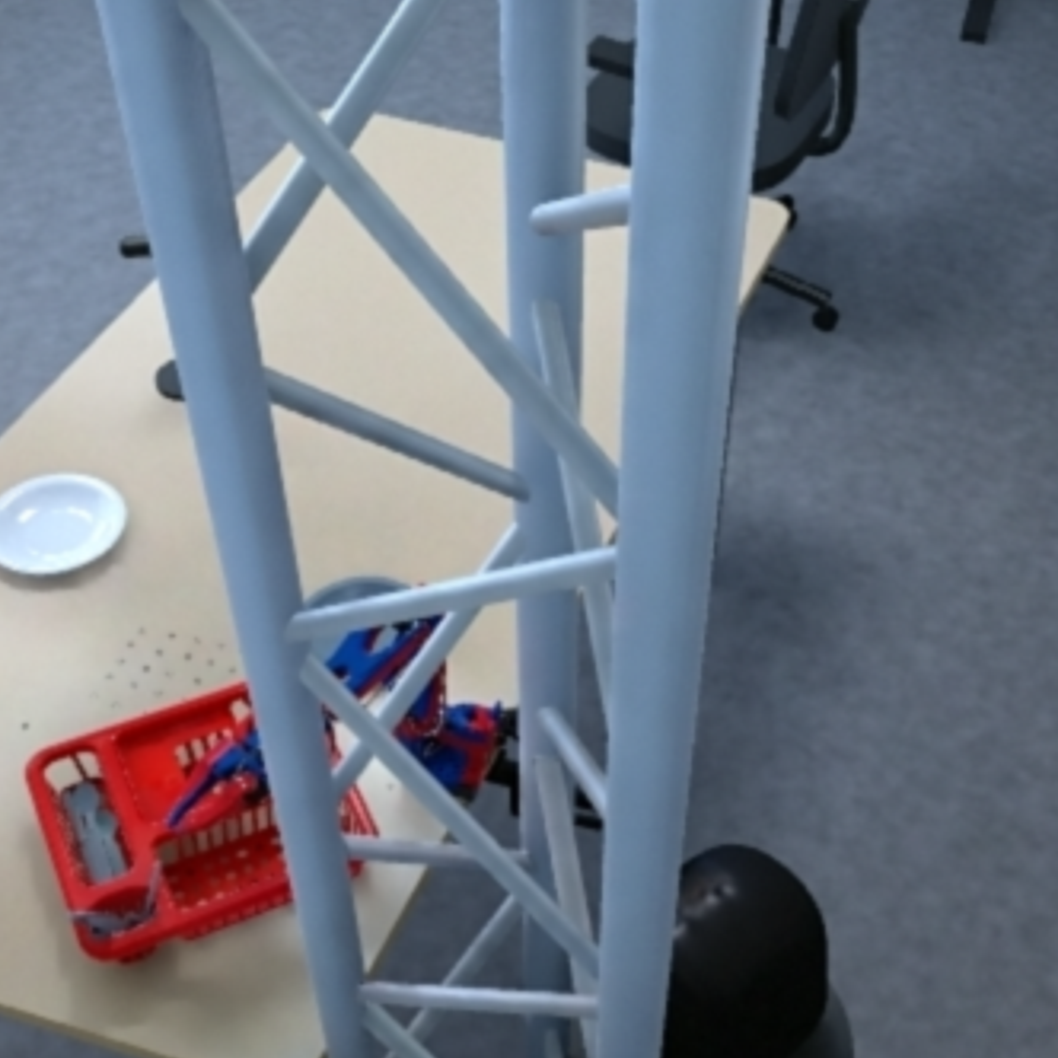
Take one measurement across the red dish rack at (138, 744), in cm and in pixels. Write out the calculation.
Real size ~ 25.5 cm
Edge pixels: (130, 717), (203, 936)
Size in pixels = sqrt((203 - 130)**2 + (936 - 717)**2) = 231 px
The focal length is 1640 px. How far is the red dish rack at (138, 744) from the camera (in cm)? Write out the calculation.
Depth = focal length * real size / size in pixels = 1640 * 25.5 / 231 = 181.0 cm
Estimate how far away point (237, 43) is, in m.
0.772
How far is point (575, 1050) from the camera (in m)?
1.872
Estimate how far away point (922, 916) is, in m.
2.595
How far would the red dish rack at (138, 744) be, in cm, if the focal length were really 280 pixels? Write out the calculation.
Depth = focal length * real size / size in pixels = 280 * 25.5 / 231 = 30.9 cm
